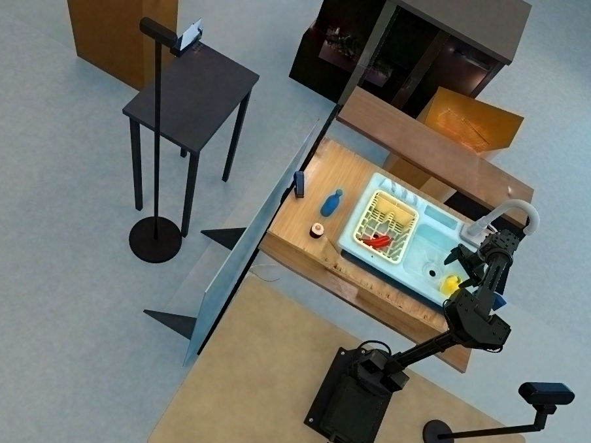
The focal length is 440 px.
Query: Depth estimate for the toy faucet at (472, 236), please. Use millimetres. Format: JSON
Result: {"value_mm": 1153}
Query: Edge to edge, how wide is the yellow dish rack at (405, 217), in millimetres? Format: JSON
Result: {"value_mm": 134}
